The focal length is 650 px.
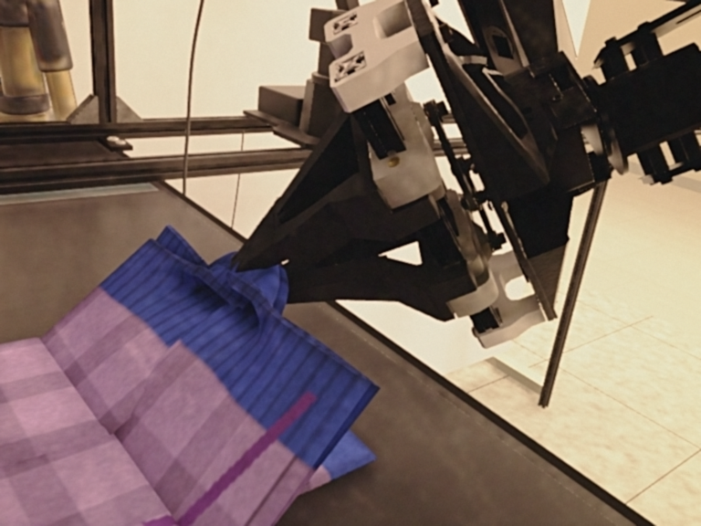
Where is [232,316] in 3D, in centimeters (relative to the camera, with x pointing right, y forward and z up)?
(-4.9, 26.8, -2.2)

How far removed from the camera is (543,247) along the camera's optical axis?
0.784 feet

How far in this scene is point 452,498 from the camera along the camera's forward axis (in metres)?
0.26

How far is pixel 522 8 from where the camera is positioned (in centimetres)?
27.8

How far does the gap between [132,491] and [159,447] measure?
17 millimetres

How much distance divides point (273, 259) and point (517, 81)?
0.12m

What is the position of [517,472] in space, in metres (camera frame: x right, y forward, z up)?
(0.072, 0.281, -0.090)

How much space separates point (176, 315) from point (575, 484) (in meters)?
0.19

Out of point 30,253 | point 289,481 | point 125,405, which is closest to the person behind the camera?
point 289,481

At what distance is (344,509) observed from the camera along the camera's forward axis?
0.25 m

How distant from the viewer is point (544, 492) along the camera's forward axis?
0.27m

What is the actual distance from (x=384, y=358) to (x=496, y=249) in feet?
0.35

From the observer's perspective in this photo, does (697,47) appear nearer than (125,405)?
Yes

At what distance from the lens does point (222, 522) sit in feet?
0.68

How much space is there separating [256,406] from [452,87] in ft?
0.40

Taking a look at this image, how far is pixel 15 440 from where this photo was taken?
231 millimetres

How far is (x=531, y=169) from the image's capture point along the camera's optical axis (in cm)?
21.3

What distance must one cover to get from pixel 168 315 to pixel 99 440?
0.06 meters

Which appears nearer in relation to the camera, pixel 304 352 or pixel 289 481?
pixel 289 481

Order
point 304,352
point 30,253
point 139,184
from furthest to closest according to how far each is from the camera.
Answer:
point 139,184 > point 30,253 > point 304,352

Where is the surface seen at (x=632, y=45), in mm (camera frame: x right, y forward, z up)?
(108, 249, 83)

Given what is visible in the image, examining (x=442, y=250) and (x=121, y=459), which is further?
(x=442, y=250)

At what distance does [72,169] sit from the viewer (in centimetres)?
56.0
